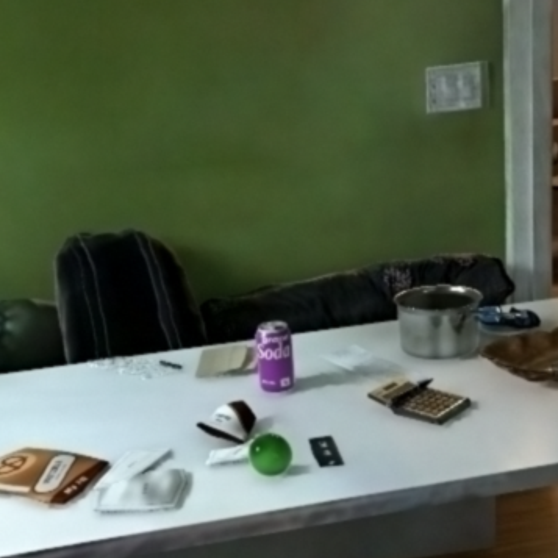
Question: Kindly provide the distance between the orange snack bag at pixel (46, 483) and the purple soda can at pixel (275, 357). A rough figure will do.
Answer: 48 centimetres

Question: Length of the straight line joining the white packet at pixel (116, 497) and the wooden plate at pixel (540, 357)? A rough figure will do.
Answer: 83 centimetres

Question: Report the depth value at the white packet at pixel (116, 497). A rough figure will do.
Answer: 127 centimetres

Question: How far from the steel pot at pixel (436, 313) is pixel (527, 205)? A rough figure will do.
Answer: 99 centimetres

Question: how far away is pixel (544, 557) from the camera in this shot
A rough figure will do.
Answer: 233 centimetres

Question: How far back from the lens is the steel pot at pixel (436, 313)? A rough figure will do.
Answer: 170 centimetres

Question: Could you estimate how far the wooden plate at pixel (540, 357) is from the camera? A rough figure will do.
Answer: 165 centimetres

